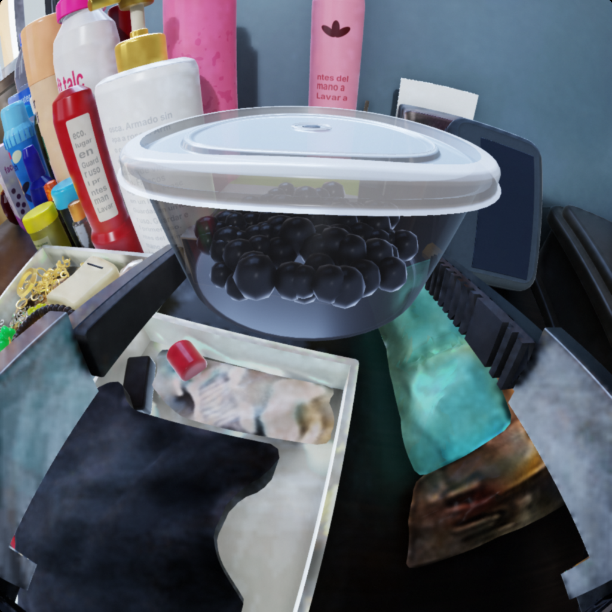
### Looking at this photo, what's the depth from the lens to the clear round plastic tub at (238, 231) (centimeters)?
5.2cm.

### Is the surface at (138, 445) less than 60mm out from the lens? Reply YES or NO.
NO.

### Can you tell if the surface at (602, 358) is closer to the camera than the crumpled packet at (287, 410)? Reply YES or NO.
NO.

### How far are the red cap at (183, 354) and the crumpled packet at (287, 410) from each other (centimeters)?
6.0cm.

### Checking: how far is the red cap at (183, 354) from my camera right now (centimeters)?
14.2cm.

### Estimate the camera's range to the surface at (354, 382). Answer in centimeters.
13.4cm.

